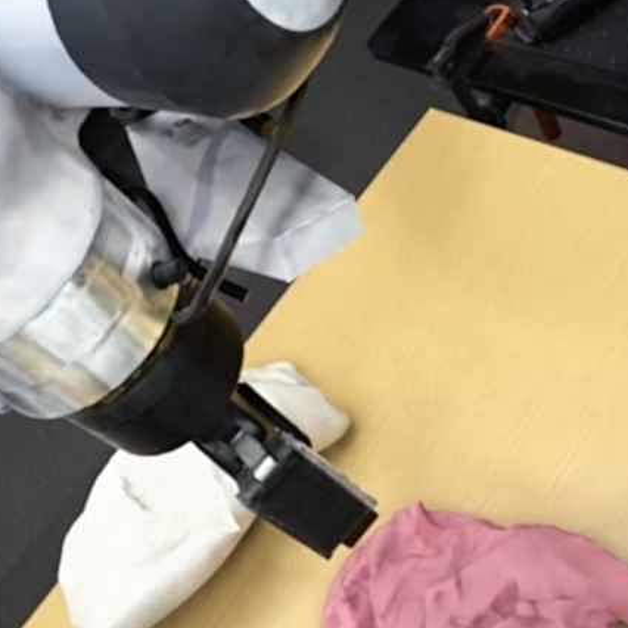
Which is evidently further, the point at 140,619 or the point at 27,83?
the point at 140,619

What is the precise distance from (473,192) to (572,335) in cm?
18.0

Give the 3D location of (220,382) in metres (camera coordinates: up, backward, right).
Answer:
(-0.027, -0.389, -0.037)

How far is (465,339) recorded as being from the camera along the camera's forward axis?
2.375ft

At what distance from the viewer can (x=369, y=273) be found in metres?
0.813

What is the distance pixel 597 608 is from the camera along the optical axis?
0.545 meters

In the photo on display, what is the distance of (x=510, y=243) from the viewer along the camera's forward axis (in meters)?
0.747

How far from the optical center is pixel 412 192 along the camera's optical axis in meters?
0.836

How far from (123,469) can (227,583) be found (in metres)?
0.126

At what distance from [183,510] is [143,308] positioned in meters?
0.400

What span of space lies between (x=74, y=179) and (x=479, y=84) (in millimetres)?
616

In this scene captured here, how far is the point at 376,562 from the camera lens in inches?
24.37

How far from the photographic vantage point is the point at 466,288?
2.455 ft

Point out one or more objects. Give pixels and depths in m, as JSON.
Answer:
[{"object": "pink cloth", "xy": [404, 622], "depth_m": 0.594}, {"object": "black cylinder", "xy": [546, 8], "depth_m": 0.794}]

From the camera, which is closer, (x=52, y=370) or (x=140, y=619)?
(x=52, y=370)

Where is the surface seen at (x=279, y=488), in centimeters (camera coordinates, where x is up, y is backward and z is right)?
(-6.9, -38.3, -1.3)

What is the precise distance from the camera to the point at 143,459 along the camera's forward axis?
0.774m
